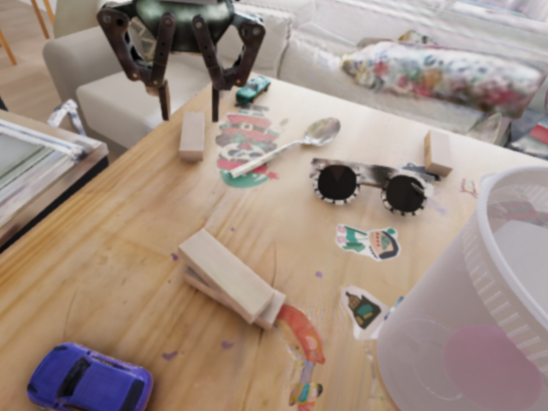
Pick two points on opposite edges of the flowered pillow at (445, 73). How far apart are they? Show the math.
True size ≈ 21.4 cm
Opposite edges: (440, 100), (452, 47)
Size in pixels = √((452 - 440)² + (100 - 47)²) = 54 px
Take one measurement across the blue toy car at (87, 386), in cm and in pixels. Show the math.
True size ≈ 6.8 cm
Opposite edges: (36, 367), (145, 407)
Size in pixels = √((145 - 36)² + (407 - 367)²) = 116 px
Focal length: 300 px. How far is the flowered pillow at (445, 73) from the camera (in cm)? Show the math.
Distance = focal length × true size / size in pixels = 300 × 21.4 / 54 = 118.9 cm
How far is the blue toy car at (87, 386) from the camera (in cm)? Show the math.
Distance = focal length × true size / size in pixels = 300 × 6.8 / 116 = 17.6 cm
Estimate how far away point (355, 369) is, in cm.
20.5
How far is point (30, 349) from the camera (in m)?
0.193
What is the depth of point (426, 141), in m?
0.392
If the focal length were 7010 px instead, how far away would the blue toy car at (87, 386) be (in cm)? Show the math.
Distance = focal length × true size / size in pixels = 7010 × 6.8 / 116 = 410.9 cm
